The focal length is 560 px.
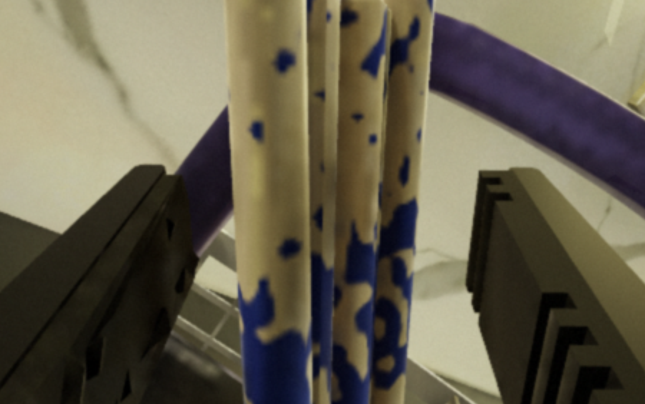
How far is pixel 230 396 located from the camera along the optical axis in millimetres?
127

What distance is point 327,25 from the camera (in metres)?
0.060

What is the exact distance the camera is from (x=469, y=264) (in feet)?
0.226

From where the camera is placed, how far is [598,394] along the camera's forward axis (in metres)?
0.033

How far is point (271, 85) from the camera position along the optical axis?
4.7cm

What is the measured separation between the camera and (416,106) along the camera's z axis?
0.075m

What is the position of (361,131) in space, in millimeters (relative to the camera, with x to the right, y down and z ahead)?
(5, -9, 66)

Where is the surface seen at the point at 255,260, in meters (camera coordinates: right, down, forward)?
(-0.006, 0.005, 0.051)

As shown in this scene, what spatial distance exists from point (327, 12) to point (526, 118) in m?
0.052

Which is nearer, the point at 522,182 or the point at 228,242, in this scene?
the point at 522,182

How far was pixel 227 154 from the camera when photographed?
0.344 feet

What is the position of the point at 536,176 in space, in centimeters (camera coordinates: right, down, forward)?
(2.5, -0.3, 6.3)

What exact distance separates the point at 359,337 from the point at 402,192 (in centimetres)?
2.0

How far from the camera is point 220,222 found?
0.110m

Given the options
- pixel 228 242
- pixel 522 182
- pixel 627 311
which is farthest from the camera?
pixel 228 242

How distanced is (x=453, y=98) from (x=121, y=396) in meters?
0.076

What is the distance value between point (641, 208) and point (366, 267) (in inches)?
2.51

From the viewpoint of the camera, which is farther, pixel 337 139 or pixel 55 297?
pixel 337 139

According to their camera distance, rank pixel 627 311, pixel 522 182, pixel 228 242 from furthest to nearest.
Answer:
pixel 228 242, pixel 522 182, pixel 627 311

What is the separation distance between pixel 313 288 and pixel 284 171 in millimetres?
22

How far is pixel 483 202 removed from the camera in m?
0.063

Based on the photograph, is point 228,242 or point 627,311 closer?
point 627,311
